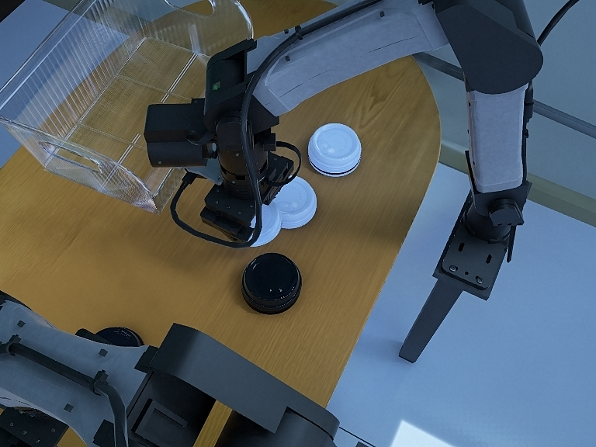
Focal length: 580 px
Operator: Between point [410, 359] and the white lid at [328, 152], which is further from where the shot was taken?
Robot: Point [410, 359].
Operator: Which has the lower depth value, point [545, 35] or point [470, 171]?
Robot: Point [545, 35].
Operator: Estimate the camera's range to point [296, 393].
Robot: 325 mm.
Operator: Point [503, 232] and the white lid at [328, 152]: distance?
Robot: 277 mm.
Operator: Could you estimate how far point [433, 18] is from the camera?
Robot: 467 mm.
